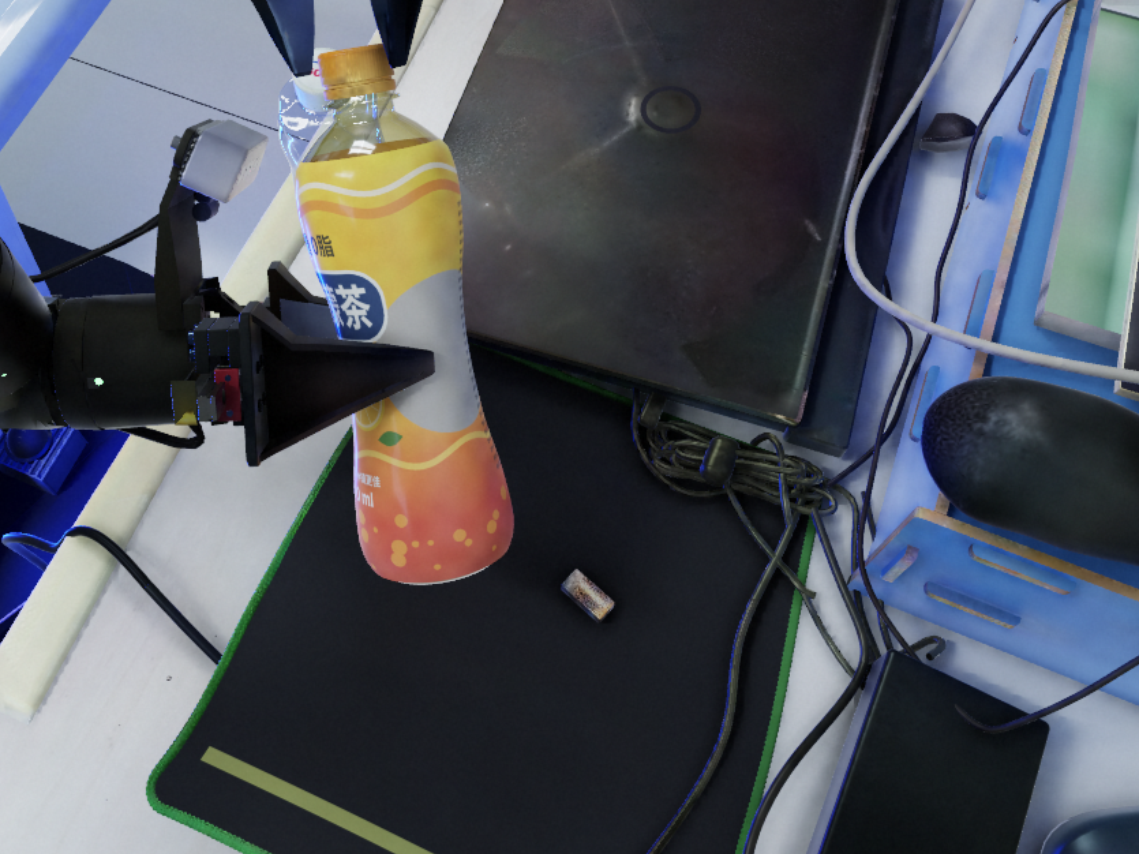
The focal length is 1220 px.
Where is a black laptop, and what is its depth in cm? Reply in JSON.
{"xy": [690, 194], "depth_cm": 70.3}
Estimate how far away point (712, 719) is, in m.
0.586
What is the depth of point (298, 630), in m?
0.613
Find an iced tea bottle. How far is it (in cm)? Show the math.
Position in the image: (412, 524)
Edge pixels: (361, 95), (442, 582)
Size in the image = sqrt((442 - 361)^2 + (582 - 95)^2) = 494 px
Actual size: about 20.5 cm
Depth = focal length * actual size / size in the image = 1220 * 20.5 / 494 = 50.6 cm
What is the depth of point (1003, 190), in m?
0.631
